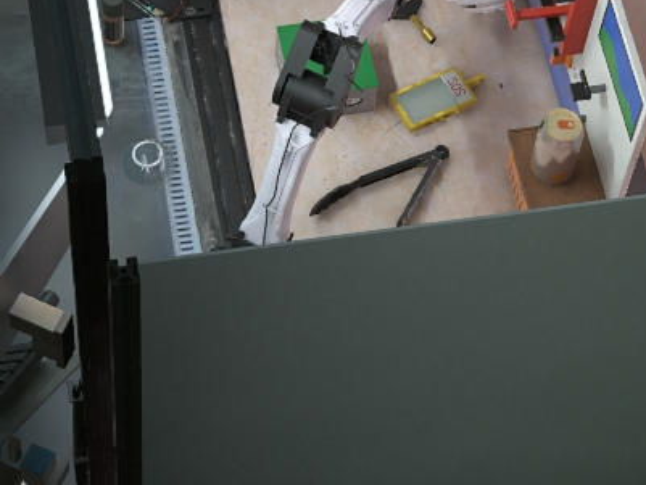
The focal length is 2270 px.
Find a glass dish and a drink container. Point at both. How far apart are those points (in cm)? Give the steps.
Glass dish: at (144, 163), depth ≈ 337.1 cm
Drink container: at (553, 149), depth ≈ 325.5 cm
Difference across the image ≈ 60.6 cm
Depth difference = 337.1 - 325.5 = 11.6 cm
Straight-line distance = √(difference across the image² + depth difference²) = √(60.6² + 11.6²) = 61.7 cm
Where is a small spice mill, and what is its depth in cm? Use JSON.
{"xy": [116, 15], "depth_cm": 343.6}
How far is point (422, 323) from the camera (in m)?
2.566
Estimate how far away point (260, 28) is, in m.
3.561
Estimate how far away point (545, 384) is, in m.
2.789
